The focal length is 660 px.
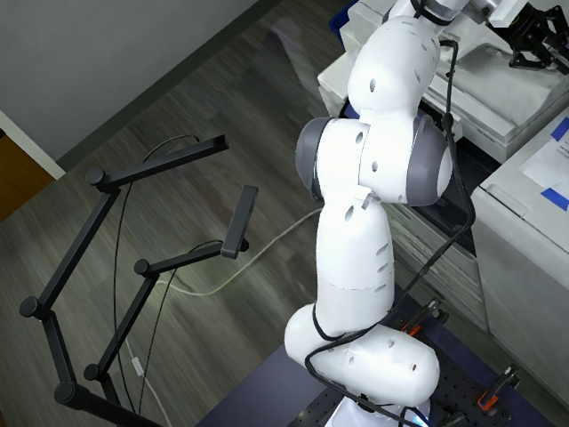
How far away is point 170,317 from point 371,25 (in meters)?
1.580

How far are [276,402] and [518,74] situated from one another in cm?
92.5

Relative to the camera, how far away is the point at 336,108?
185.6cm

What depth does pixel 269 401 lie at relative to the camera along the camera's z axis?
57.47 inches

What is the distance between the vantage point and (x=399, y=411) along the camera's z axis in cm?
118.6

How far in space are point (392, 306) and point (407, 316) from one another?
51.9cm

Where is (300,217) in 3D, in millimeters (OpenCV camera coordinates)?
(65, 17, 2769)

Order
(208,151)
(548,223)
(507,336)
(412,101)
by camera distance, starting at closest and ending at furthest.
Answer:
(412,101), (208,151), (548,223), (507,336)

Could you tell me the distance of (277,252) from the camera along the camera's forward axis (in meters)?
2.718

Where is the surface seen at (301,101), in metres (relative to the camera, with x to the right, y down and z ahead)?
(0.081, -0.523, 3.089)

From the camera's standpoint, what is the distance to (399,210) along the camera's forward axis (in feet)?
6.862

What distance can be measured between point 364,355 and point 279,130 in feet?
7.030

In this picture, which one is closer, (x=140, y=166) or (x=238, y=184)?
(x=140, y=166)

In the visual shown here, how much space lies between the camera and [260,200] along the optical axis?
2878mm

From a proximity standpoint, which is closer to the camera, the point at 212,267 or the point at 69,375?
the point at 69,375

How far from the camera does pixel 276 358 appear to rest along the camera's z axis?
1505 millimetres

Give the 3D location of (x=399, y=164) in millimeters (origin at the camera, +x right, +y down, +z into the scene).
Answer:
(149, -64, 854)

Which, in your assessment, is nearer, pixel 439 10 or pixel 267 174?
pixel 439 10

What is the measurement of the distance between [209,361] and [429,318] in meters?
1.328

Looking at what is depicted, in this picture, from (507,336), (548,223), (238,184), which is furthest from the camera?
(238,184)

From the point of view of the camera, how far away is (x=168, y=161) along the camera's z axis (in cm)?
116.6

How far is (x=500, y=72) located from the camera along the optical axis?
5.081ft

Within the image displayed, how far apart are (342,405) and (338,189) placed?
0.554 m
